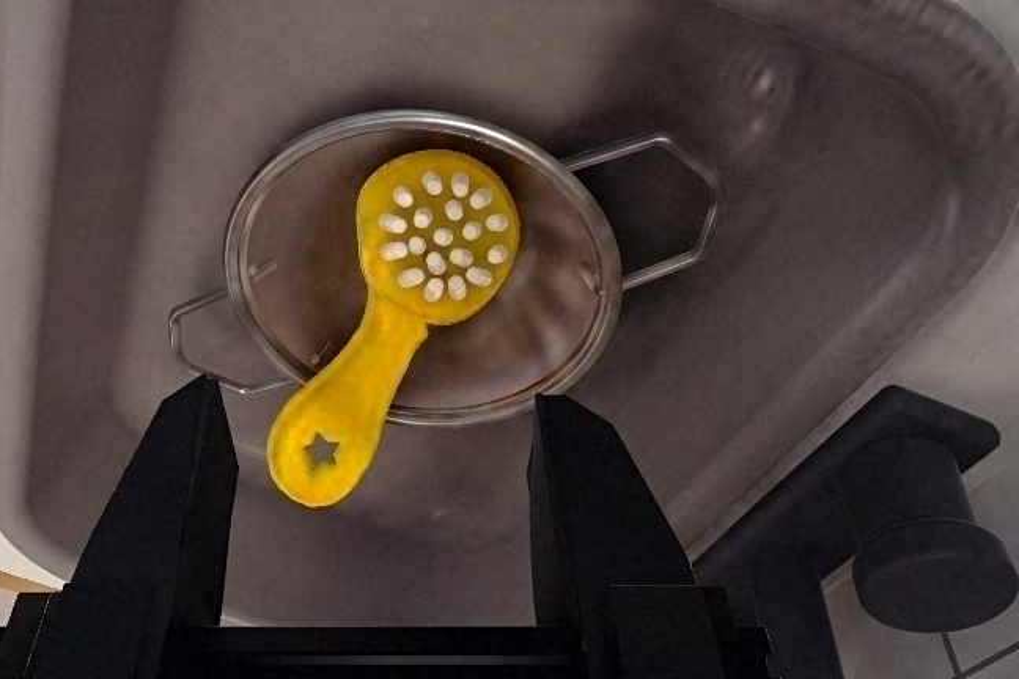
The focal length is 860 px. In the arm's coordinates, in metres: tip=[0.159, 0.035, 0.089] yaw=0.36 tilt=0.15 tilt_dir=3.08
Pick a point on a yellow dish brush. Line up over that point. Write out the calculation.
Yellow dish brush: pixel (411, 264)
Where the gripper would land: (451, 134)
Offset right in the picture ≈ -0.007 m
Offset up in the picture ≈ -0.025 m
Picture right, in the arm's axes = (cos(yaw), sin(yaw)) = (cos(0.36), sin(0.36)) = (0.936, 0.352)
Picture up, in the arm's axes = (-sin(yaw), cos(yaw)) = (-0.352, 0.936)
Move = offset right × picture right + offset up × picture up = -0.007 × (0.936, 0.352) + (-0.025) × (-0.352, 0.936) = (0.002, -0.026) m
New position = tip + move = (0.159, 0.035) + (0.002, -0.026) = (0.161, 0.009) m
Length of the move = √(0.002² + (-0.026)²) = 0.026 m
Lined up before moving (within 0.02 m)? 0.026 ≥ 0.02, so no
